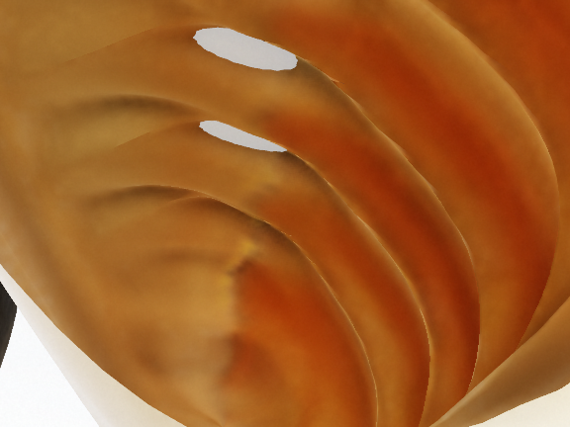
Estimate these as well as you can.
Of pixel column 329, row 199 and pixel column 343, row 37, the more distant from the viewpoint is pixel column 329, row 199.
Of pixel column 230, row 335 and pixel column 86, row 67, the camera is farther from pixel column 230, row 335.
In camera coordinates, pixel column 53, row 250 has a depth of 9 cm.
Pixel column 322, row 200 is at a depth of 10 cm.
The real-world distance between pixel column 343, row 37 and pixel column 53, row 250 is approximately 5 cm.
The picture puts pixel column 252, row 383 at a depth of 11 cm.
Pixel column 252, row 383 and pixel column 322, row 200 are 4 cm apart.
